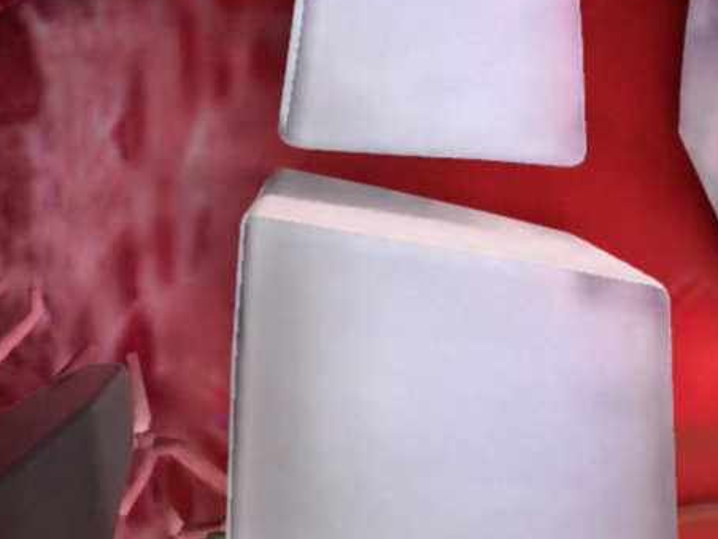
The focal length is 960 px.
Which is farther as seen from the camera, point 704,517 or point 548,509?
point 704,517

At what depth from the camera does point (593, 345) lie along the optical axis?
103 mm

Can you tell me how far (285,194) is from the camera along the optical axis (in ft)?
0.394

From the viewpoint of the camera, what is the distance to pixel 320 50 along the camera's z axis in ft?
0.357

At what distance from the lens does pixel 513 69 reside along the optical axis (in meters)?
0.112

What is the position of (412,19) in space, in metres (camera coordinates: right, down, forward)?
(0.006, -0.028, 0.108)

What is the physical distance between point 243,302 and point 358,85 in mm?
29

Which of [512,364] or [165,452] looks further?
[165,452]

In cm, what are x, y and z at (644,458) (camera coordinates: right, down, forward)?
(3.1, 2.0, 10.4)

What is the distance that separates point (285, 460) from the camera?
0.336 feet

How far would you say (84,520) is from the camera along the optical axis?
9.4cm

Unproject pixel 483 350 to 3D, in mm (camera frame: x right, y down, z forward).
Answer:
(13, 9, 103)

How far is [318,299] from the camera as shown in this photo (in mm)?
102

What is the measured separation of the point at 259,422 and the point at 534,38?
5.3 centimetres

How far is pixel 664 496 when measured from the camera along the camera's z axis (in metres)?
0.103

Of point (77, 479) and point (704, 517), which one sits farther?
point (704, 517)

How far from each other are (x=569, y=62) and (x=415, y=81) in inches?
0.73

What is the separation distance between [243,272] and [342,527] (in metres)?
0.029

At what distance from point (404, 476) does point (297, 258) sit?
0.085 ft

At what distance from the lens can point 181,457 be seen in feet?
0.482

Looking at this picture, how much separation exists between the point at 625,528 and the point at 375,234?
0.041 meters
